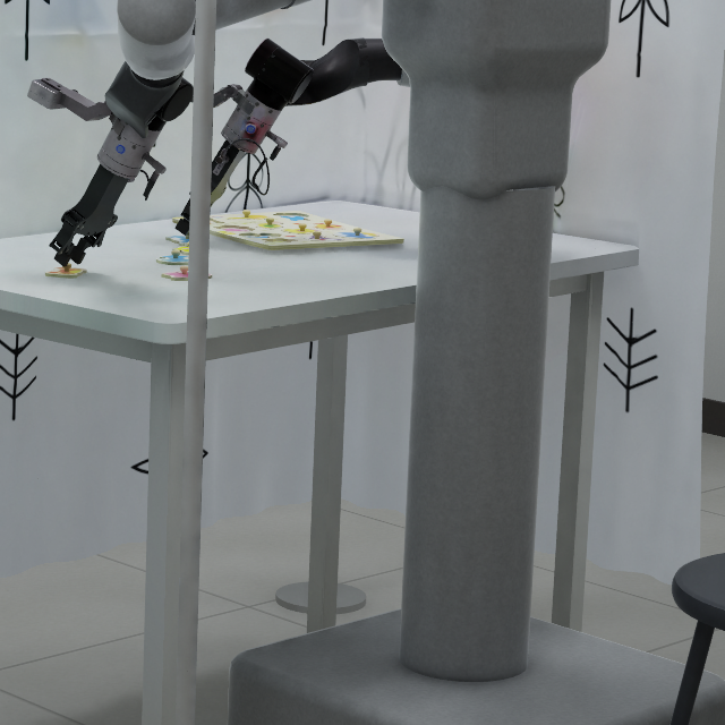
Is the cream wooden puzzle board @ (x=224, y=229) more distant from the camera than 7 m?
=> no
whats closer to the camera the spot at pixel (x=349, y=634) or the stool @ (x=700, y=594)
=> stool @ (x=700, y=594)
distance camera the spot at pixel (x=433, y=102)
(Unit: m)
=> 3.02
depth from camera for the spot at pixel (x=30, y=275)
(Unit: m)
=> 3.13
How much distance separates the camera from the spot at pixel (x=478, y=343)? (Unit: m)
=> 3.05
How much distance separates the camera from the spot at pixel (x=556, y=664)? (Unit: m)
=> 3.22
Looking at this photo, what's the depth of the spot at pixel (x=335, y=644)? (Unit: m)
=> 3.26
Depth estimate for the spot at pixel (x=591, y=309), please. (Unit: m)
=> 3.60
